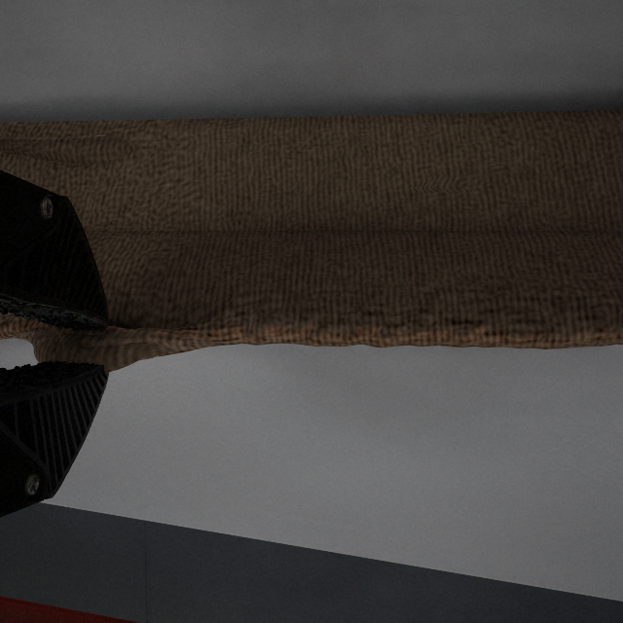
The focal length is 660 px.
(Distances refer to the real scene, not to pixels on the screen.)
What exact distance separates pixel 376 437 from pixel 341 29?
18.4cm

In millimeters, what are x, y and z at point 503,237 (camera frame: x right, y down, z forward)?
(61, -24, 210)

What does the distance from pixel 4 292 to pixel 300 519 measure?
25.7cm

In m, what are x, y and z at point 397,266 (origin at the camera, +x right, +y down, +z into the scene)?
(0.027, -0.014, 0.206)

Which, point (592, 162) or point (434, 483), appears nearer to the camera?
point (592, 162)

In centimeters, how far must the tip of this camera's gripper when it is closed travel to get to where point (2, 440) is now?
6.7

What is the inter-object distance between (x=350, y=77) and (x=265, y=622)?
182.9 centimetres

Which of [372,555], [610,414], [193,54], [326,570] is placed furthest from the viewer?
[326,570]

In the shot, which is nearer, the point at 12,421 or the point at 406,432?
the point at 12,421

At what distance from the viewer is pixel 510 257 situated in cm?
20.3

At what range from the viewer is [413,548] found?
35.6 centimetres

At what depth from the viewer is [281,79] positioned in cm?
23.4

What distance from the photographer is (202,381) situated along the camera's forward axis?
313mm

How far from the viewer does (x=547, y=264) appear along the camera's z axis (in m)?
0.200

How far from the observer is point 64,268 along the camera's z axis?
0.161 meters

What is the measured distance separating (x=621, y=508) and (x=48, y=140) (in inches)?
12.02

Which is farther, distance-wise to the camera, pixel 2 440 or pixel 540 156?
pixel 540 156

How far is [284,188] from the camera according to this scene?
0.226 metres

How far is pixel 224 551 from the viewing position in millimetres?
1652

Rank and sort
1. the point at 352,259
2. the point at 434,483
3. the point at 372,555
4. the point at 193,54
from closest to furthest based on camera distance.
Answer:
the point at 352,259 < the point at 193,54 < the point at 434,483 < the point at 372,555

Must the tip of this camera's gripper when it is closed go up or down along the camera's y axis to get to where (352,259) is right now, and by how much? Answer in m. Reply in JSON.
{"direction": "up", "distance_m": 0.026}

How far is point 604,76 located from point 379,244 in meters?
0.095

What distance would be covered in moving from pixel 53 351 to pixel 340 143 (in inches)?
4.56

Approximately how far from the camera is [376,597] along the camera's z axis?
167.2cm

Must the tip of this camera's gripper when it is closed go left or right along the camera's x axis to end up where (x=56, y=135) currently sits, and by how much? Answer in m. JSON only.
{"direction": "left", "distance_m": 0.027}

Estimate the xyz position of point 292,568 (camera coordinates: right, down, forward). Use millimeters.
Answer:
(-48, 648, 1654)

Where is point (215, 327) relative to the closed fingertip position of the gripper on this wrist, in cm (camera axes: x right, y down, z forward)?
(3.8, -0.5, 0.4)
